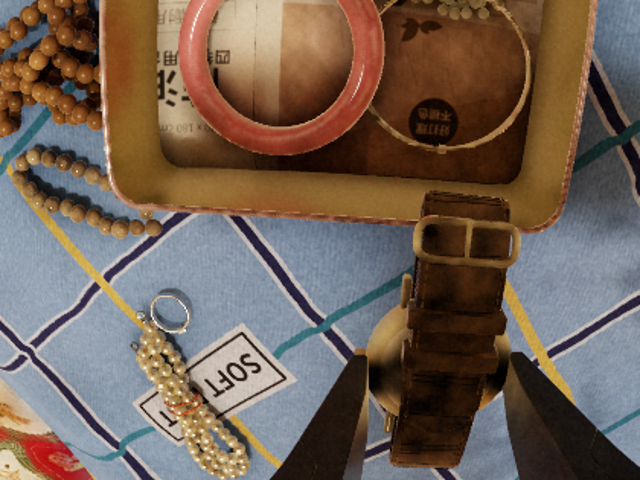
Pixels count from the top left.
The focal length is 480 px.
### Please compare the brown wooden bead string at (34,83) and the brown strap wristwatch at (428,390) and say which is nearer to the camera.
The brown strap wristwatch, it seems.

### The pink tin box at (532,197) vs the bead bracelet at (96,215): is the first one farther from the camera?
no

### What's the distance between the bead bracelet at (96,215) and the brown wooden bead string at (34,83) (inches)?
Straight line: 2.6 in.

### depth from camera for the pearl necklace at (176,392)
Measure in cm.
Somewhere near 23.7 cm.

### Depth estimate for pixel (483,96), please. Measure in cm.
Approximately 17.4 cm.

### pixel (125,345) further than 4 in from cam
yes

